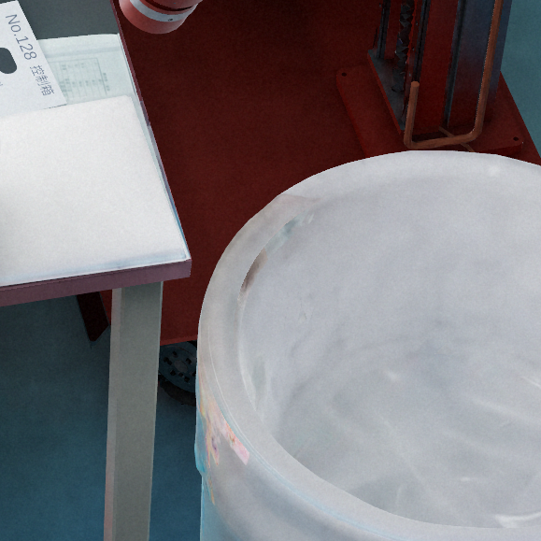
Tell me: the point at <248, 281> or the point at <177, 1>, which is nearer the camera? the point at <177, 1>
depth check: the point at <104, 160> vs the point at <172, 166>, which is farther the point at <172, 166>
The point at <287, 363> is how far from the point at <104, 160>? approx. 0.42 m
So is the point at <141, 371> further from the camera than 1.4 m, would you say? yes
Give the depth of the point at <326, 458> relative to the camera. approx. 2.96 m
